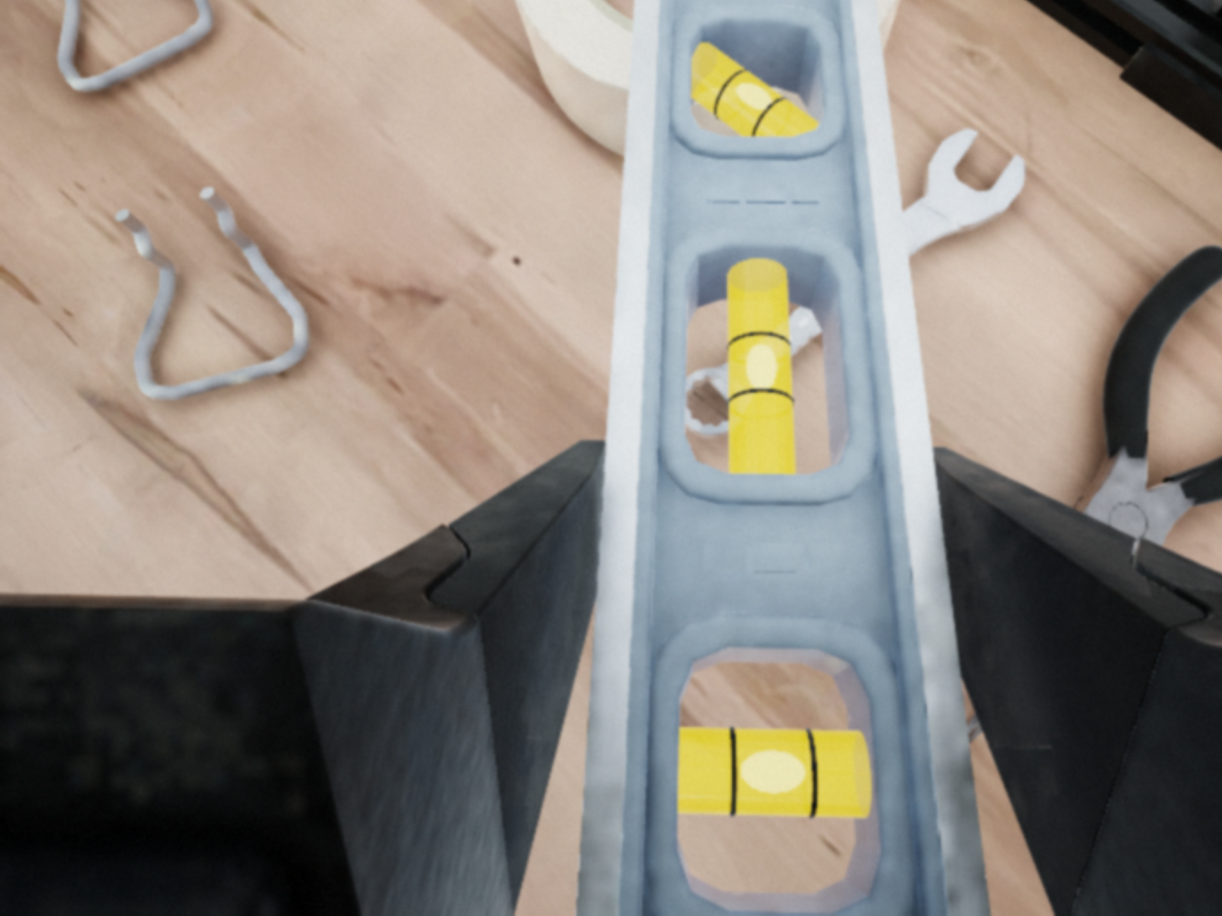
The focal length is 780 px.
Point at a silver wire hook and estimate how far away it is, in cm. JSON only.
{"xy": [121, 71], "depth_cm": 25.7}
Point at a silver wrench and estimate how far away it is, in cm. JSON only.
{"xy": [957, 209], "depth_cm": 22.9}
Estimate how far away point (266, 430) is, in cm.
23.2
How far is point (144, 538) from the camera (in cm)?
22.7
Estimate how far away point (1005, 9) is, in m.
0.252
